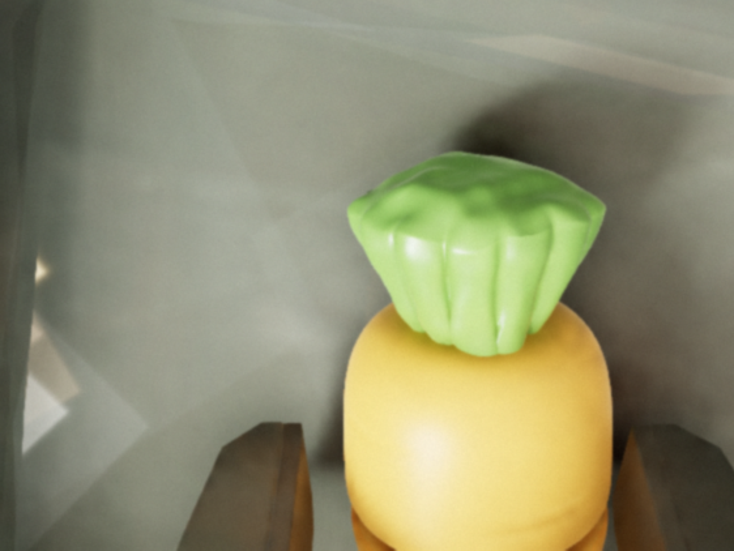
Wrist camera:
Q: If I wanted my jaws lined up with the surface at (39, 98), how far would I slide sideways?
A: Left by 6.5 centimeters.
Q: How far are the tips of the gripper jaws from the surface at (588, 21)?
A: 6.9 centimeters.
Q: Horizontal alignment with the surface at (683, 253) requires moving which way, left or right?
A: Right.
Q: How far must you still advance to be level with the surface at (39, 98)?
A: 3.5 centimeters.
Q: Give the along-axis distance from the fingertip plane to the surface at (683, 253).
A: 2.3 centimeters.
